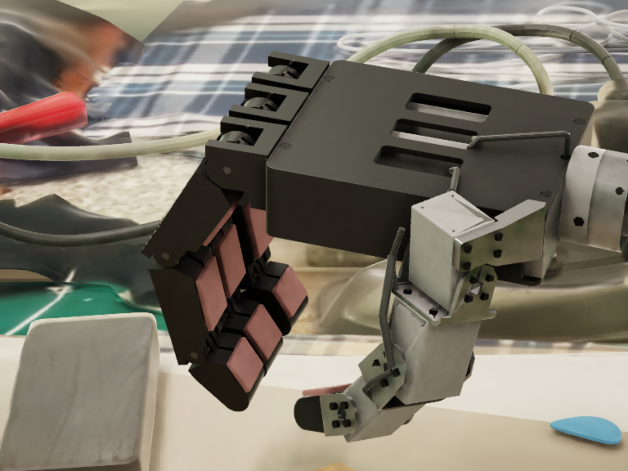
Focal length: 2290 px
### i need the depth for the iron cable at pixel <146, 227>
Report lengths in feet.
4.7 feet

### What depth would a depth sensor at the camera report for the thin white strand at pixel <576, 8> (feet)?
6.4 feet

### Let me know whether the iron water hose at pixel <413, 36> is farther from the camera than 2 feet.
yes

